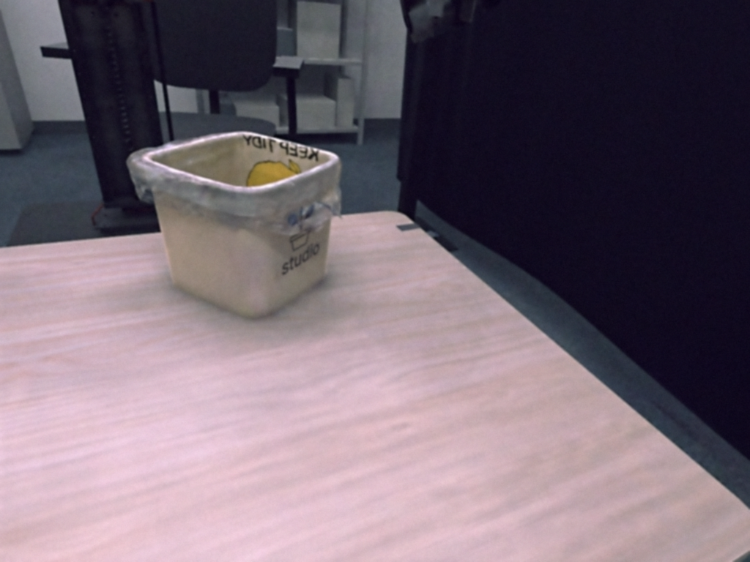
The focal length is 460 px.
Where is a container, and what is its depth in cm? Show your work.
Location: (172, 182)
Opposite edges: (129, 172), (340, 189)
Span in pixels = √((340 − 129)² + (189 − 172)²) = 212 px
True span ≈ 20.7 cm
Distance from the camera = focal length × true span ÷ span in pixels = 460 × 20.7 ÷ 212 = 44.9 cm
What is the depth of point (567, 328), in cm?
153.0
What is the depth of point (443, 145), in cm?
178.6
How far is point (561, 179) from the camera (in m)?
1.340
